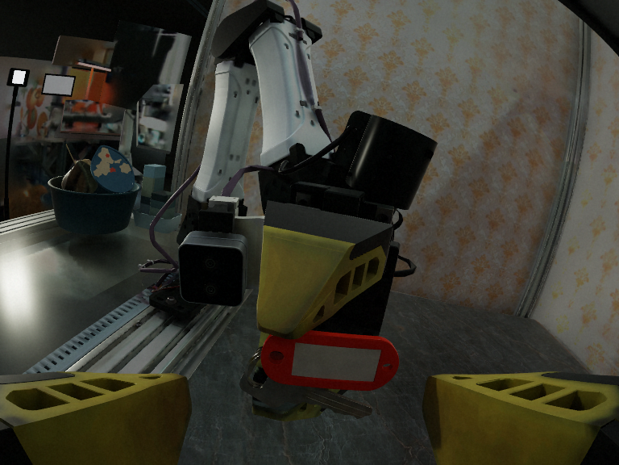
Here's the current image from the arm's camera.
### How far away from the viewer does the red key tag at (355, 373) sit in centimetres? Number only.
10.0

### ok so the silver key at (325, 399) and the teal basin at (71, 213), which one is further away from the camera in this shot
teal basin

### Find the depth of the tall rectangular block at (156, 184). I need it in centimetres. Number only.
70.5

